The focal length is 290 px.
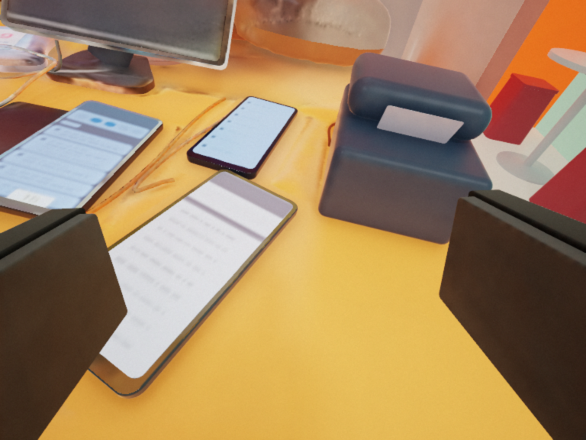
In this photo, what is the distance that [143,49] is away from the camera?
1.125 feet

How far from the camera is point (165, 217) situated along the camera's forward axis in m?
0.221

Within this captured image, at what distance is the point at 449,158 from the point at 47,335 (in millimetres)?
245

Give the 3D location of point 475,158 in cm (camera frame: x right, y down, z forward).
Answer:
(14.4, -4.9, 22.7)

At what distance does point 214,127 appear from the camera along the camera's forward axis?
12.76 inches

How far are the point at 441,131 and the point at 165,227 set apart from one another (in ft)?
0.737

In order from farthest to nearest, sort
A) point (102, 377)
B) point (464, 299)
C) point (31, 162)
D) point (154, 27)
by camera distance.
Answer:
point (154, 27)
point (31, 162)
point (102, 377)
point (464, 299)

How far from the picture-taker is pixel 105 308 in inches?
2.45

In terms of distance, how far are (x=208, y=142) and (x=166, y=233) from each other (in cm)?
12.8

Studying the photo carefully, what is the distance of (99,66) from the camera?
0.392 metres

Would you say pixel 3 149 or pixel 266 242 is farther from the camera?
pixel 3 149

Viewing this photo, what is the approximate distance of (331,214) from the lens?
250 millimetres

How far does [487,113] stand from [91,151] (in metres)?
0.333

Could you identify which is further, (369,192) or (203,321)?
(369,192)

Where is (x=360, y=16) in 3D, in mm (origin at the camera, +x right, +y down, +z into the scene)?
(114, -343, 484)

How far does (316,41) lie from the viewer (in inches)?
19.87

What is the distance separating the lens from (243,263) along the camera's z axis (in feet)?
0.661
